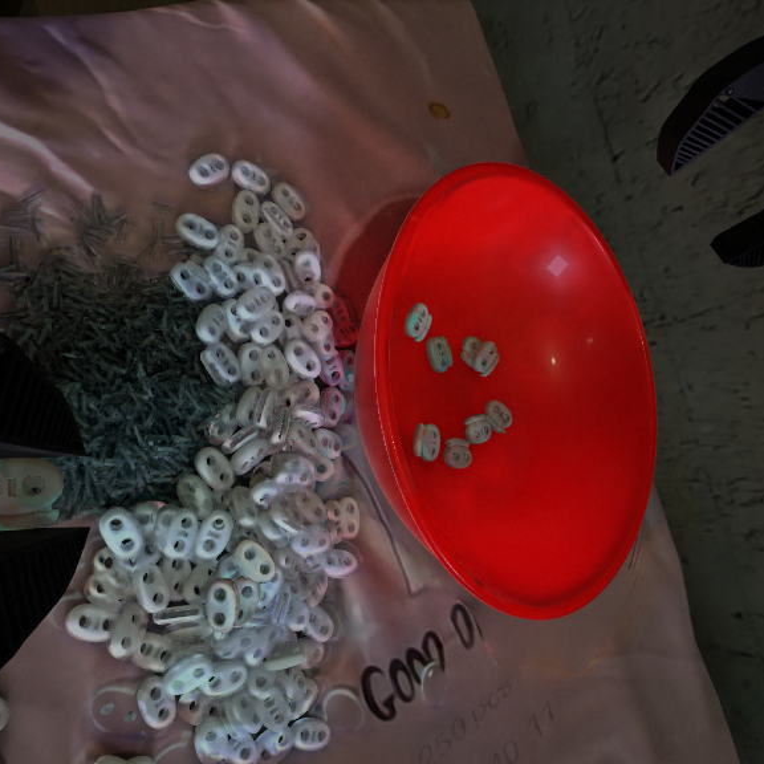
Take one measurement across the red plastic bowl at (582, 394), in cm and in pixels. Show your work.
Actual span ≈ 24.9 cm
Opposite edges: (505, 163), (505, 614)
Apparent span = 614 − 163 = 451 px
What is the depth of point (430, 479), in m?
0.413
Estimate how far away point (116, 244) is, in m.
0.309
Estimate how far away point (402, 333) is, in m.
0.413
